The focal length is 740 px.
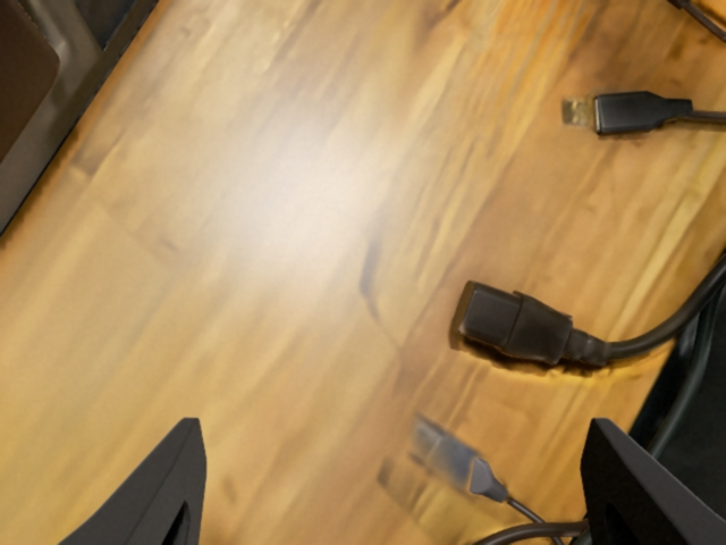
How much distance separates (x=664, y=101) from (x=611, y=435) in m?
0.232

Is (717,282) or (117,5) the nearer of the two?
(117,5)

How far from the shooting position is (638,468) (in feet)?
0.380

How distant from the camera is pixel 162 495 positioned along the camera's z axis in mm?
112

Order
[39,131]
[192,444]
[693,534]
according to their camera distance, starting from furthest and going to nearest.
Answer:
1. [39,131]
2. [192,444]
3. [693,534]

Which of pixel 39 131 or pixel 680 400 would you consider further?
pixel 680 400

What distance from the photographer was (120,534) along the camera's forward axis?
99 mm

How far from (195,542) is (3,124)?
0.542 feet

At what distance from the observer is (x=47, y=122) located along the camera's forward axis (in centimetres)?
27.6

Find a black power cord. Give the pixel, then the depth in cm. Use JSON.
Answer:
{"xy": [524, 337], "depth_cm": 28.3}

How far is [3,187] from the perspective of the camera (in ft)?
0.895

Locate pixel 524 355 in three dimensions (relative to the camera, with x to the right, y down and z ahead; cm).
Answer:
(6.3, 3.2, 28.6)

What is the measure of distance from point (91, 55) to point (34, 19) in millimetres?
51

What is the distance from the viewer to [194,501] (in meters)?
0.131

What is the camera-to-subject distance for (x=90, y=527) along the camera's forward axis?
0.329ft

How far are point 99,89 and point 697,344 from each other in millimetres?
274

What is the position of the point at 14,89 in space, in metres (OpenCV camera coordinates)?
(-0.109, -0.057, 0.230)

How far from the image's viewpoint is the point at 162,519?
0.112 m
